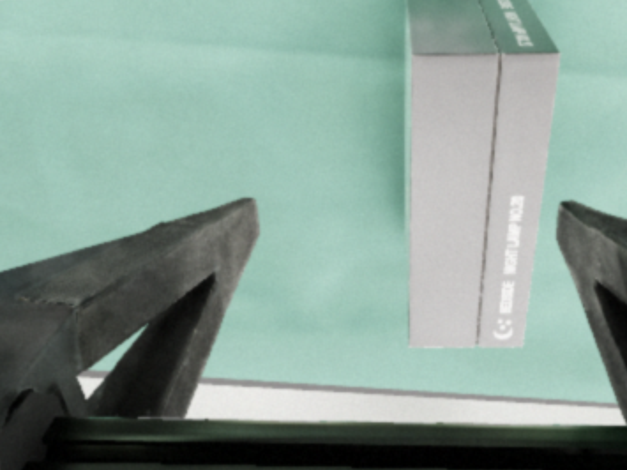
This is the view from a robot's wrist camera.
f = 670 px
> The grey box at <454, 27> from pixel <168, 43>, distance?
14.8 cm
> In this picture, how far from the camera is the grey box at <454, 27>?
24.4 cm
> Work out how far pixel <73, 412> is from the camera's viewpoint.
10.1 cm
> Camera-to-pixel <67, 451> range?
9.4 cm
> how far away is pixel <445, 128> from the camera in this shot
24.0 cm
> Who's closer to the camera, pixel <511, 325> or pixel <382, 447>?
pixel <382, 447>
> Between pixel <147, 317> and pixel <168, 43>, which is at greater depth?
pixel <168, 43>
